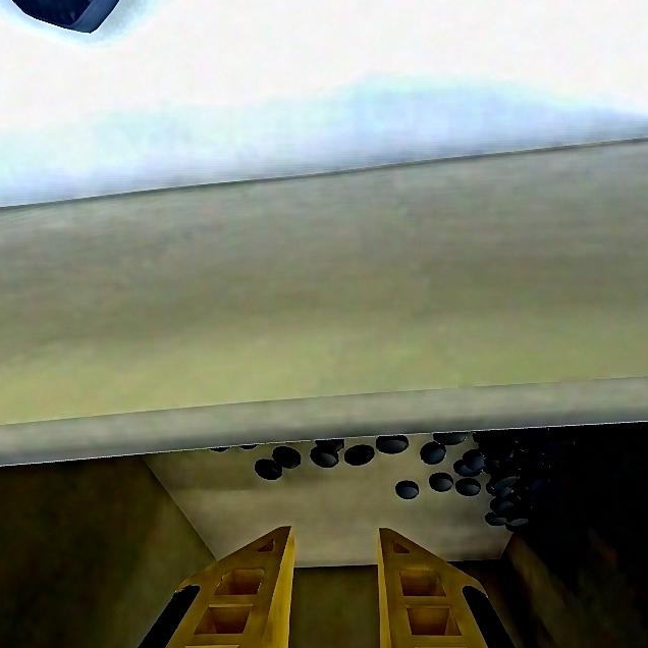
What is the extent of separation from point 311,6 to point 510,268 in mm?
65

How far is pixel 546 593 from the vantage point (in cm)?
13.2

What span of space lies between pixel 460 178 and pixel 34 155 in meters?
0.090

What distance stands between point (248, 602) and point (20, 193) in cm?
11.1

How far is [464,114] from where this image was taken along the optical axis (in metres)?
0.071

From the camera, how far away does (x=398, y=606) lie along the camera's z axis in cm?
7.4

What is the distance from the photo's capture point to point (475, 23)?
6.4 cm

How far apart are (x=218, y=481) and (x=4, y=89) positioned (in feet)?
0.446

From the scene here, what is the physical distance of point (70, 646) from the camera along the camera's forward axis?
9.7 cm

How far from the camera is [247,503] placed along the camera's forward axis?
0.155 meters

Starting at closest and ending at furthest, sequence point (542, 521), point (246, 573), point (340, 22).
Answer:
point (340, 22)
point (246, 573)
point (542, 521)

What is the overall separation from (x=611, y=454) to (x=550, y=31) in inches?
4.36

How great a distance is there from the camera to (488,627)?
0.067 meters

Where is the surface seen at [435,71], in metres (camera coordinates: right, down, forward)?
(0.023, -0.048, 0.068)

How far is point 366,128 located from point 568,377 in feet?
0.234

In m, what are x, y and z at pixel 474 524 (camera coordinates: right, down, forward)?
(0.079, 0.105, 0.159)

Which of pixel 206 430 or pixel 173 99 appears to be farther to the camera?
pixel 173 99

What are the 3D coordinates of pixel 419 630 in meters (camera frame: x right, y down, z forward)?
(0.025, 0.078, 0.076)

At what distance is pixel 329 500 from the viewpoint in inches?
5.94

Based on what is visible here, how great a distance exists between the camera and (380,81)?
6.9cm

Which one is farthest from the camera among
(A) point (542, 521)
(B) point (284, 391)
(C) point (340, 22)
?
(A) point (542, 521)

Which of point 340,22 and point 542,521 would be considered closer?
point 340,22

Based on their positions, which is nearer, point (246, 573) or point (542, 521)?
point (246, 573)
